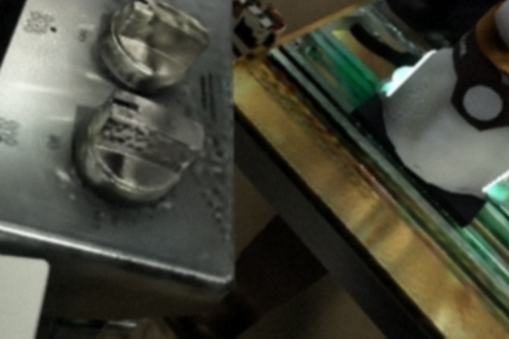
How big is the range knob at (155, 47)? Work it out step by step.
Actual size ≈ 5.0 cm
Opposite edges: (111, 18), (189, 70)
Size in the image = √((189 - 111)² + (70 - 18)²) = 94 px
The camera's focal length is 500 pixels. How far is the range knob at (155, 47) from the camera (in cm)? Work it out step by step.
Depth = focal length × actual size / size in the image = 500 × 5.0 / 94 = 26.6 cm
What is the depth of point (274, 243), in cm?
67.9
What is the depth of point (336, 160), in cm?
57.4
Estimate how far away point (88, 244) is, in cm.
21.3
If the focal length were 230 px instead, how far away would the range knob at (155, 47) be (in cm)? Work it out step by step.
Depth = focal length × actual size / size in the image = 230 × 5.0 / 94 = 12.2 cm
